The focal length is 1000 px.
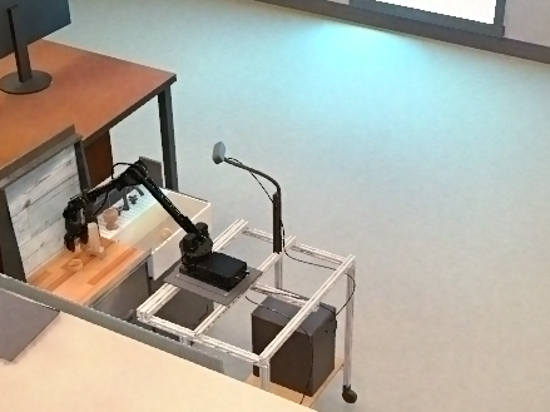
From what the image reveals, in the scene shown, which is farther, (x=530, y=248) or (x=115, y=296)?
(x=530, y=248)

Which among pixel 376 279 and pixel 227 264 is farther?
pixel 376 279

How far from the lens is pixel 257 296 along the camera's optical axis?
385.2 centimetres

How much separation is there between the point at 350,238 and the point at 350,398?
39.25 inches

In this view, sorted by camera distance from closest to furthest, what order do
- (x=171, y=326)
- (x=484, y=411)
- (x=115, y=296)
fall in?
(x=171, y=326), (x=115, y=296), (x=484, y=411)

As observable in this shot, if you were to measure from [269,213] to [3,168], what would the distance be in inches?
66.48

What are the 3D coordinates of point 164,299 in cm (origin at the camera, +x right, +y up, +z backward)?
(-31.6, -27.0, -287.2)

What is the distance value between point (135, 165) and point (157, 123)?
222.8 cm

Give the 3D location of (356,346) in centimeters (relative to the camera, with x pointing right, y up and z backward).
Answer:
(29.5, -50.9, -359.4)

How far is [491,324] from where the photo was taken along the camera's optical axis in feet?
12.089

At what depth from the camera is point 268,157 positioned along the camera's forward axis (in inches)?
187.58

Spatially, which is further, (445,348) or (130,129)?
(130,129)

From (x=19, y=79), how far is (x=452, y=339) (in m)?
1.877

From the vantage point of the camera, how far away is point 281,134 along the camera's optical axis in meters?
4.953

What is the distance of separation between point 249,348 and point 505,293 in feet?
3.396

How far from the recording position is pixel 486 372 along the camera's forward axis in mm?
3464

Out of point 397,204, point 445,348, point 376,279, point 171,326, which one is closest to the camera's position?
point 171,326

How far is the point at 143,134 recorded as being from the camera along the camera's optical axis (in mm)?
4964

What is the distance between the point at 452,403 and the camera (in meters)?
3.335

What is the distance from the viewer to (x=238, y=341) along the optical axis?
11.900ft

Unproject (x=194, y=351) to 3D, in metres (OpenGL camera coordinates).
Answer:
(-0.200, -0.363, -2.488)

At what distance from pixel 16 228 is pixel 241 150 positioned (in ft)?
6.493

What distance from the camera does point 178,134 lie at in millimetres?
4961
